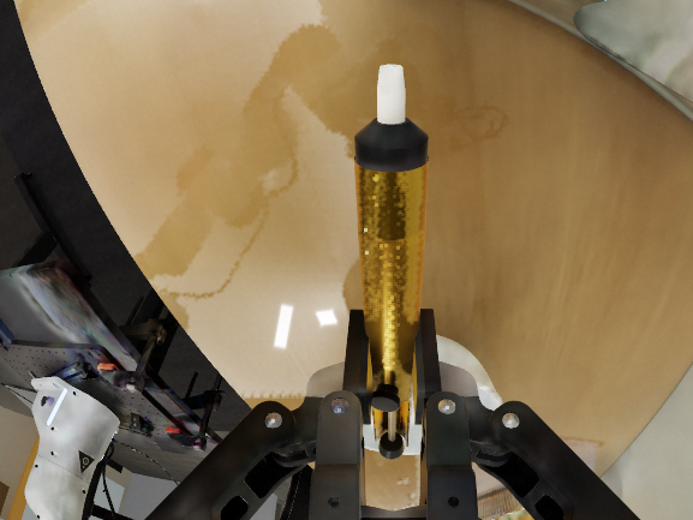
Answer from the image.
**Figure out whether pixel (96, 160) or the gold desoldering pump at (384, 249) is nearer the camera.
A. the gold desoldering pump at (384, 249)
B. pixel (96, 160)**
A. the gold desoldering pump at (384, 249)

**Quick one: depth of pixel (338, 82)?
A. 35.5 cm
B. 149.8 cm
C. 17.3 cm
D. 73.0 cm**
C. 17.3 cm

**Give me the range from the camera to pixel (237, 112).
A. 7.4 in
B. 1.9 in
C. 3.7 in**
A. 7.4 in

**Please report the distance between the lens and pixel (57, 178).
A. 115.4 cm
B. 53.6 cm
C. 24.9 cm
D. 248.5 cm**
A. 115.4 cm

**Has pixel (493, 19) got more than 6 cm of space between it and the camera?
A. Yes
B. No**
A. Yes

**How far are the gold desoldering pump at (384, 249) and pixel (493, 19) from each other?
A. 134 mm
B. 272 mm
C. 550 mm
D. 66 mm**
A. 134 mm

